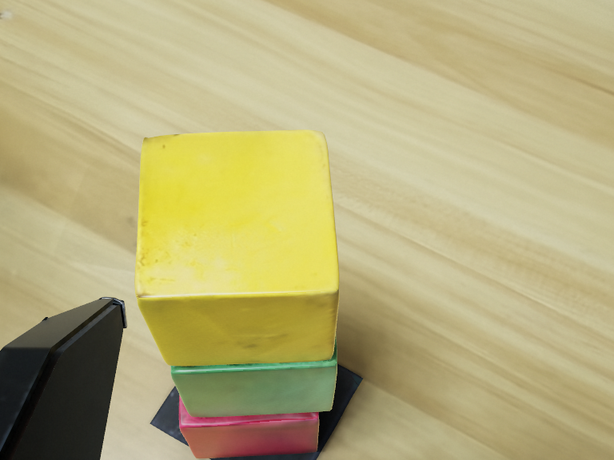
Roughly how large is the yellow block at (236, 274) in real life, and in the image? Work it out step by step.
True size ≈ 5.2 cm
Edge pixels: (232, 131), (239, 364)
Size in the image = √((239 - 232)² + (364 - 131)²) = 233 px
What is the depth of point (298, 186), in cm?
14.8
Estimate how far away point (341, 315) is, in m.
0.264
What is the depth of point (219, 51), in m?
0.324
